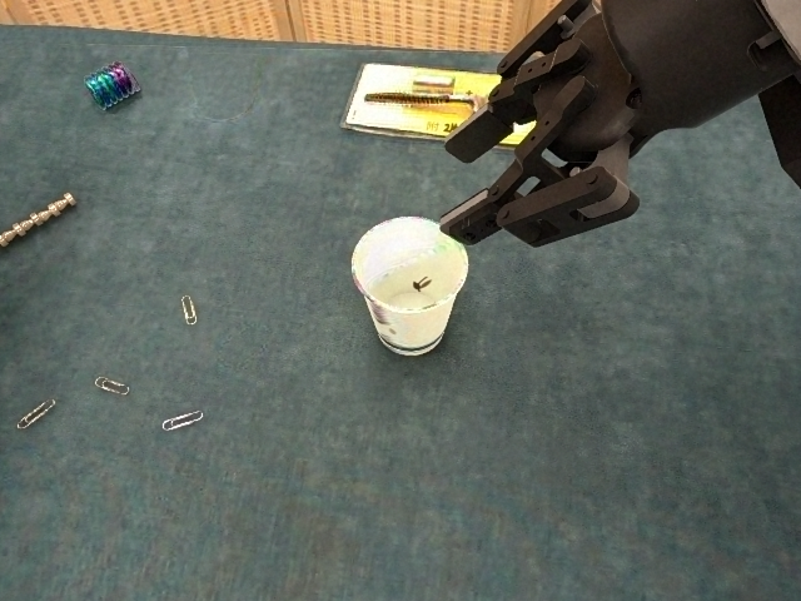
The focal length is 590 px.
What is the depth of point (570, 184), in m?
0.25
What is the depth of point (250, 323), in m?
0.47
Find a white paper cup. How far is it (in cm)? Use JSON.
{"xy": [406, 282], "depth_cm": 46.6}
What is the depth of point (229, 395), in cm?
44.2
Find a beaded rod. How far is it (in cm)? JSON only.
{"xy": [34, 217], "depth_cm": 52.4}
